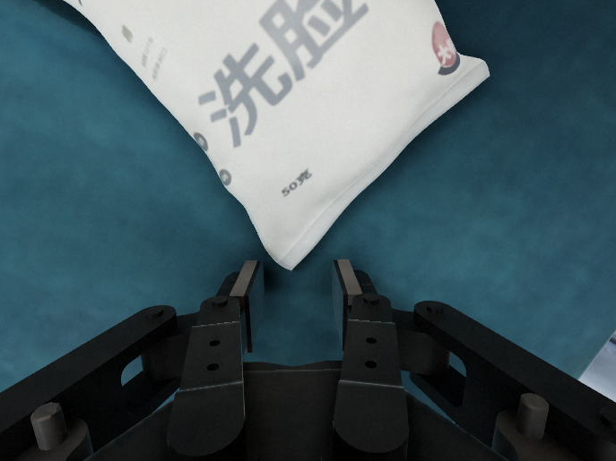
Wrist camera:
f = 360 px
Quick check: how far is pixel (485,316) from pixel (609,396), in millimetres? Somewhere around 623 millimetres.
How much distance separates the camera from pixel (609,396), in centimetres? Approximately 58.5 centimetres.
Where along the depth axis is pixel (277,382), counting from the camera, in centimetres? It's 8.0 centimetres away.
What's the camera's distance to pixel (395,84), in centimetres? Its depth is about 11.9 centimetres.
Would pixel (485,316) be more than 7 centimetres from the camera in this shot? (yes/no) Yes
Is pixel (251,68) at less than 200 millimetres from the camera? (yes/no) Yes
